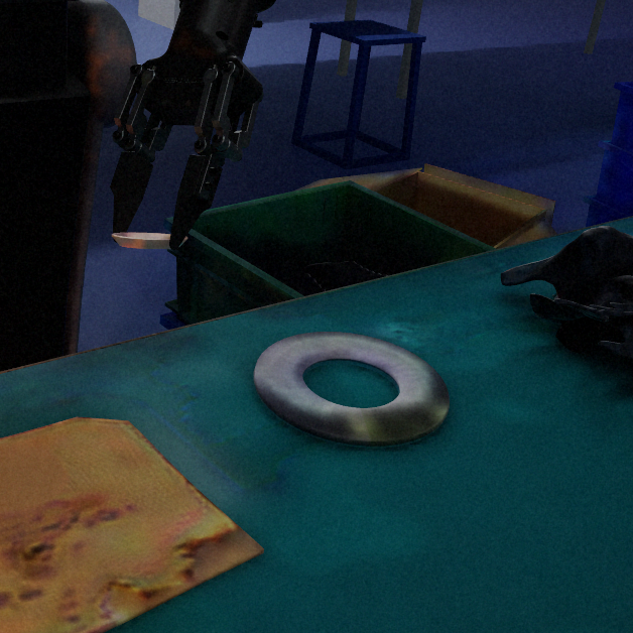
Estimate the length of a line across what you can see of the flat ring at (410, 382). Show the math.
True size ≈ 13.2 cm
Opposite edges: (254, 372), (449, 407)
Size in the image = sqrt((449 - 254)^2 + (407 - 372)^2) = 198 px
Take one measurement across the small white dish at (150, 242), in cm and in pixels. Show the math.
True size ≈ 3.5 cm
Opposite edges: (115, 240), (169, 240)
Size in the image = 169 - 115 = 54 px
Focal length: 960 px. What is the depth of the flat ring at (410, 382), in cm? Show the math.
Distance from the camera = focal length * true size / size in the image = 960 * 13.2 / 198 = 64.0 cm
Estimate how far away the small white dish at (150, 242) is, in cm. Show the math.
Distance from the camera = focal length * true size / size in the image = 960 * 3.5 / 54 = 62.2 cm
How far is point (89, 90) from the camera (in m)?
1.040
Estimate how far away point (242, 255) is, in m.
1.667
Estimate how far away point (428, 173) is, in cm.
242.4
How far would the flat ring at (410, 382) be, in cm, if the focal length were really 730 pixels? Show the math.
Distance from the camera = focal length * true size / size in the image = 730 * 13.2 / 198 = 48.7 cm
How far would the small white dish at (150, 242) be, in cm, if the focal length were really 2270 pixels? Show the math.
Distance from the camera = focal length * true size / size in the image = 2270 * 3.5 / 54 = 147.1 cm
